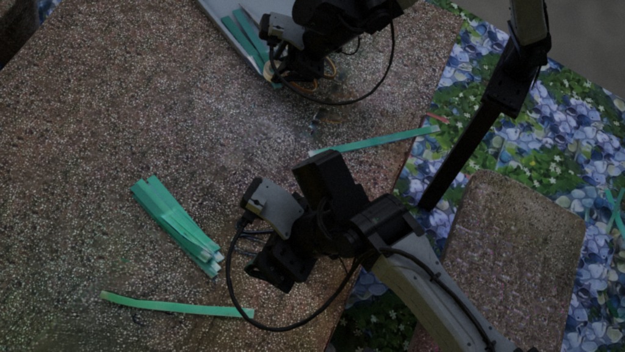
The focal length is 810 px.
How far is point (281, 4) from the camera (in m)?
1.664
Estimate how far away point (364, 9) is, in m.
1.333
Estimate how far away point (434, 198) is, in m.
2.105
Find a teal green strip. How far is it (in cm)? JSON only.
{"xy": [361, 143], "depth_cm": 153.1}
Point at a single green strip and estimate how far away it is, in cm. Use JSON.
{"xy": [193, 310], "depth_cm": 130.0}
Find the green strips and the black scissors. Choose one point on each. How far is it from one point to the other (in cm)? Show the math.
Green strips: at (179, 236), depth ≈ 135.7 cm
Black scissors: at (249, 237), depth ≈ 138.1 cm
Offset across the image ≈ 11.6 cm
Depth offset = 138.1 − 135.7 = 2.4 cm
Distance = √(offset across the image² + depth offset²) = √(11.6² + 2.4²) = 11.8 cm
